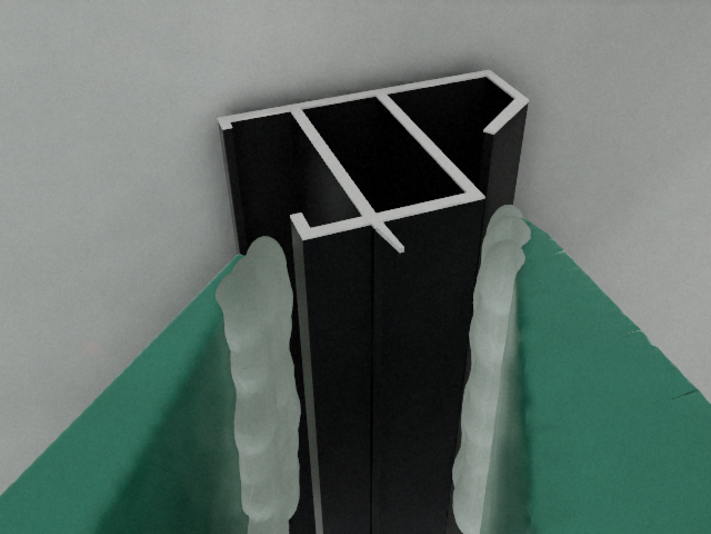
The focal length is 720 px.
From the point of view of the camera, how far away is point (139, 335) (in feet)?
0.312

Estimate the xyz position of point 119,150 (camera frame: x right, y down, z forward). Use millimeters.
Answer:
(-26, -13, 79)

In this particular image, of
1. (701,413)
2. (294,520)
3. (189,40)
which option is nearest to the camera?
(701,413)

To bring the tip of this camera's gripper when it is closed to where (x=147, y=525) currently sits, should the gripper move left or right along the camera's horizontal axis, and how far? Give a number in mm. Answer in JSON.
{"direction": "left", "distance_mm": 24}

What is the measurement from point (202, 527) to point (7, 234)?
41mm

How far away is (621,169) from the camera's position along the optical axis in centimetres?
11.1

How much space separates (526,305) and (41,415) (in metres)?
0.069

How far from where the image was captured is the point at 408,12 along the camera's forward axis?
0.083 metres

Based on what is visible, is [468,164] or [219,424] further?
[468,164]

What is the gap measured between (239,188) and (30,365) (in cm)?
3.7

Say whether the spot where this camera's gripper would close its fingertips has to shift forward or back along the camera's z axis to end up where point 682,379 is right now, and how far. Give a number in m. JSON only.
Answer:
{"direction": "back", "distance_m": 0.036}

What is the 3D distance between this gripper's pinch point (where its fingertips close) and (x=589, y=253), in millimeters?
44

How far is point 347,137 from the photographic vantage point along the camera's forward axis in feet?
0.281

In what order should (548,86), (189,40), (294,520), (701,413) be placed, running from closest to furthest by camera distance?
(701,413) < (189,40) < (548,86) < (294,520)

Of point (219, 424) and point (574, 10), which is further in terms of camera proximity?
point (574, 10)

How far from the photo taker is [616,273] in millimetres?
126

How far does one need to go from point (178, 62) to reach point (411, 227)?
32 mm

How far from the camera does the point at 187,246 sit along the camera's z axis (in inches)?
3.54

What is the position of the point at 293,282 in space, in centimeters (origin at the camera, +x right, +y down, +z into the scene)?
(-0.8, 0.2, 9.6)

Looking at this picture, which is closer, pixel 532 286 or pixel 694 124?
pixel 532 286

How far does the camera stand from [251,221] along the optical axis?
88 millimetres

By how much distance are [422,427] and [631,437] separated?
0.122 ft

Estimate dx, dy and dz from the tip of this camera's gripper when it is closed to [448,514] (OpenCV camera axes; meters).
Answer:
(0.006, 0.031, 0.030)

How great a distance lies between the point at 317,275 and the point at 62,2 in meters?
0.036

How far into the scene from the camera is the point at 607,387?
0.054 metres

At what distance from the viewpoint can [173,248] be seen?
8.9cm

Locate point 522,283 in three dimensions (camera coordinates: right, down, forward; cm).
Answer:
(1.6, 0.2, 6.7)
